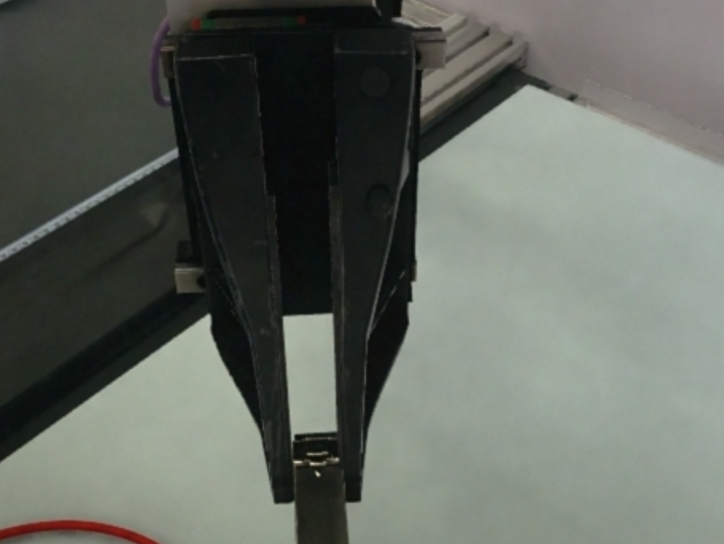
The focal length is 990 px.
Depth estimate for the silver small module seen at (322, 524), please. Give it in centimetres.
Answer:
about 24.8 centimeters
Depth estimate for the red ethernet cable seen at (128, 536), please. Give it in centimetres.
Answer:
about 56.7 centimeters
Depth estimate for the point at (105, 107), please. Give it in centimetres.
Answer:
about 91.7 centimeters
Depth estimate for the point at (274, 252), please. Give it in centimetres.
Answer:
about 27.2 centimeters
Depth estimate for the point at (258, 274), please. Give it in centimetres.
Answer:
about 27.0 centimeters
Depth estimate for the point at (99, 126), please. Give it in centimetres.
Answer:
about 89.3 centimeters
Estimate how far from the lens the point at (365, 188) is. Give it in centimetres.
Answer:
about 27.3 centimeters
